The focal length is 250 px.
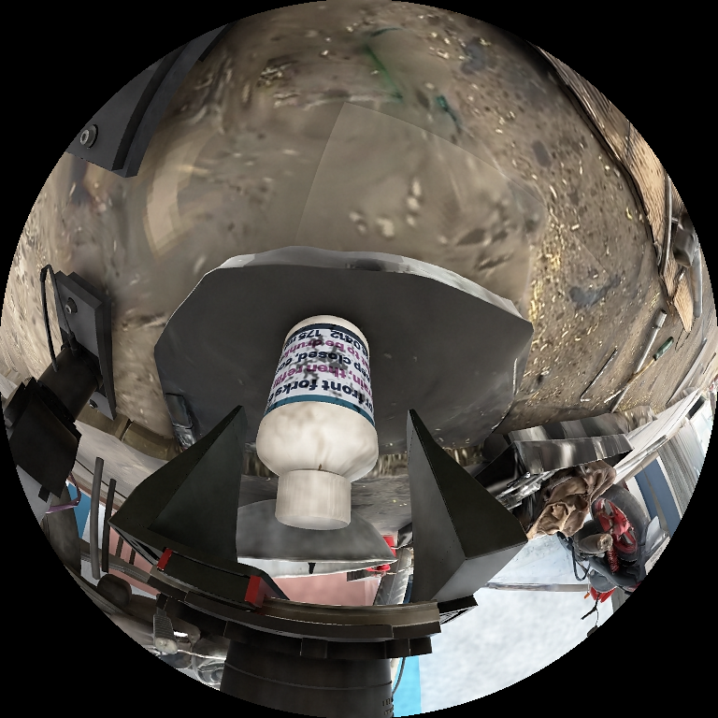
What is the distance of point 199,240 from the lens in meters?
0.14

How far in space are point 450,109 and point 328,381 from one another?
0.19 meters

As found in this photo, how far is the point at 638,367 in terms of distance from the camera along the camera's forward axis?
0.756 ft

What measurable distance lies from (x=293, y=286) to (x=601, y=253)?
11.13 inches

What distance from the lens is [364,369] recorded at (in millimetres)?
127

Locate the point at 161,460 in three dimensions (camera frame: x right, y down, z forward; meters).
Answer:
(-0.255, 0.131, 0.230)

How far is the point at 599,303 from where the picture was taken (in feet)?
0.58

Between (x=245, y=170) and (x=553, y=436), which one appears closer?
(x=245, y=170)

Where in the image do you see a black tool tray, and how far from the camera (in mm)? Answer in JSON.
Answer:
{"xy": [506, 470], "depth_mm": 211}

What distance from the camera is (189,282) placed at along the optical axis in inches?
6.11

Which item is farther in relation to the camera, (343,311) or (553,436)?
(553,436)

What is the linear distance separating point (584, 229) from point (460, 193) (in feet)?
0.44

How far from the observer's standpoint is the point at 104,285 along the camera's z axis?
13.7 centimetres

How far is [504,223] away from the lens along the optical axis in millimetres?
144

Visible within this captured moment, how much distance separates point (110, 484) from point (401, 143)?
923mm

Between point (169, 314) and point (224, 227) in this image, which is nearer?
point (224, 227)

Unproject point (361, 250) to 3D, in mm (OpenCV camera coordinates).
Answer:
(2, -74, 158)

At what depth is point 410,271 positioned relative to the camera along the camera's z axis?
5.27 inches
